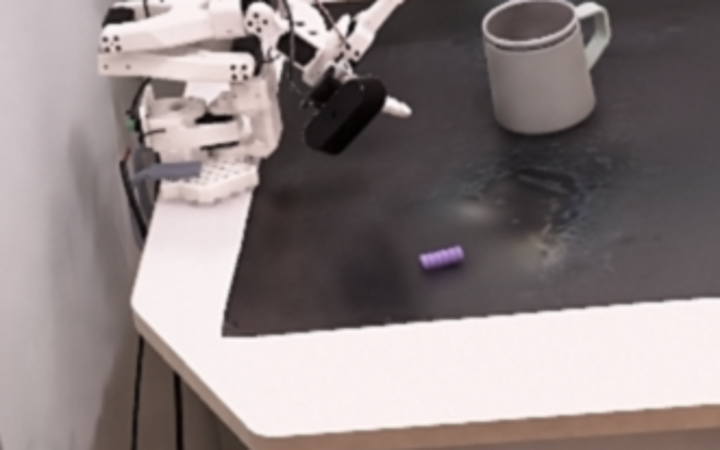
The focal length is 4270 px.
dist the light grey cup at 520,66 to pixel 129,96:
0.52 meters.
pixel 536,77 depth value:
3.83 meters.
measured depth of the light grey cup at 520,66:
3.83 meters.
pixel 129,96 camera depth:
4.19 meters.
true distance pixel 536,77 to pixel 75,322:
0.48 meters.
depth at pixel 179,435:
3.90 meters.
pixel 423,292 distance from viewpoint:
3.66 meters.
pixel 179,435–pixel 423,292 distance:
0.35 meters.
